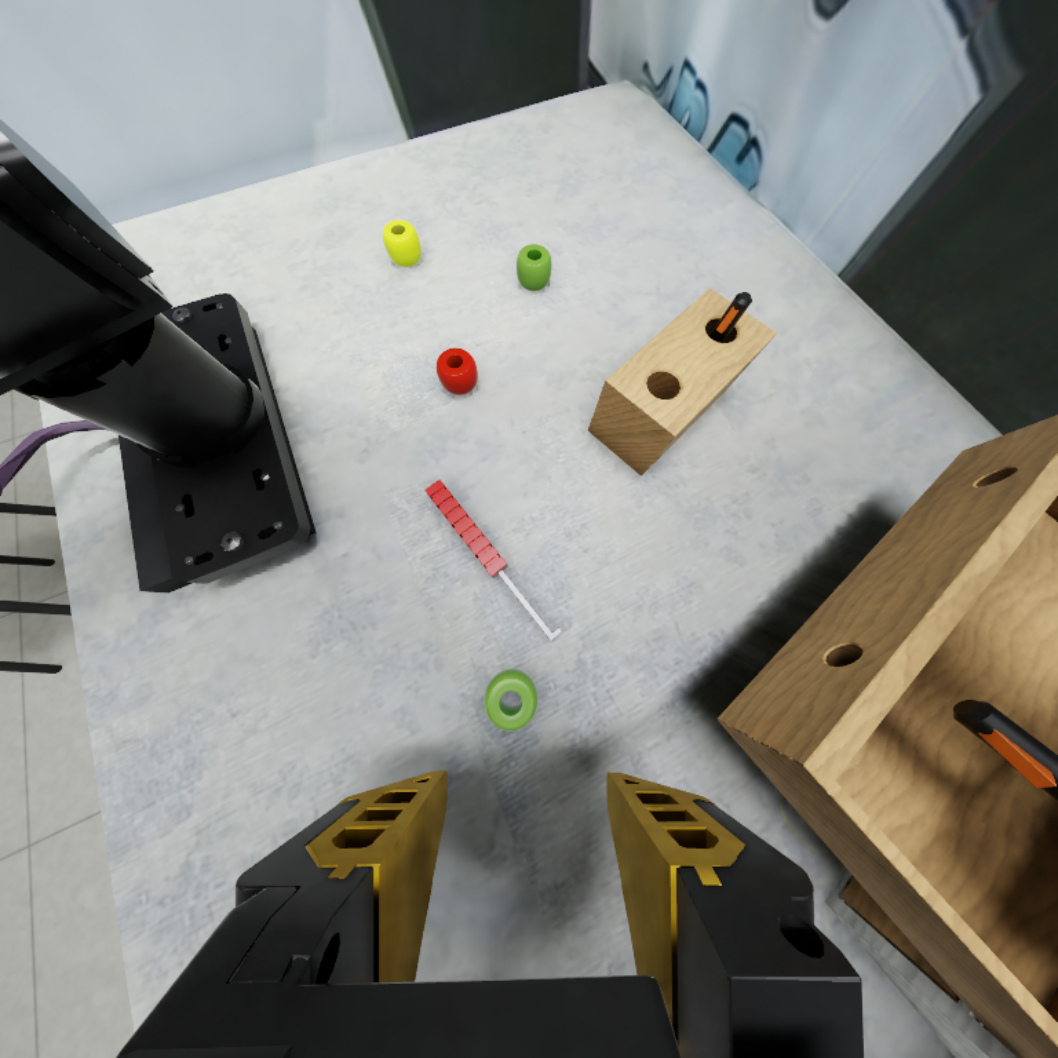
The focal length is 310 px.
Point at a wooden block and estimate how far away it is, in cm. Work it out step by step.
Pixel: (648, 427)
Endpoints: (644, 344), (709, 407)
Size in pixels = √((709 - 644)² + (407 - 344)²) = 91 px
Physical size ≈ 5.3 cm
Distance from the camera = focal length × physical size / size in pixels = 310 × 5.3 / 91 = 18.1 cm
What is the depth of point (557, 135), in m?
0.32
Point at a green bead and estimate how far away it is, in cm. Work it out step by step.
Pixel: (499, 683)
Endpoints: (491, 680), (531, 720)
Size in pixels = √((531 - 491)² + (720 - 680)²) = 57 px
Physical size ≈ 2.8 cm
Distance from the camera = focal length × physical size / size in pixels = 310 × 2.8 / 57 = 15.2 cm
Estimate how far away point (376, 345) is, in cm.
24.1
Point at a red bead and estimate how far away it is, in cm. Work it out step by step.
Pixel: (458, 374)
Endpoints: (437, 371), (478, 371)
Size in pixels = 478 - 437 = 41 px
Physical size ≈ 2.8 cm
Distance from the camera = focal length × physical size / size in pixels = 310 × 2.8 / 41 = 21.2 cm
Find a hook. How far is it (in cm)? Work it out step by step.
Pixel: (452, 509)
Endpoints: (430, 484), (554, 637)
Size in pixels = √((554 - 430)² + (637 - 484)²) = 197 px
Physical size ≈ 11.9 cm
Distance from the camera = focal length × physical size / size in pixels = 310 × 11.9 / 197 = 18.7 cm
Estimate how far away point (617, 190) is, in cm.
29.4
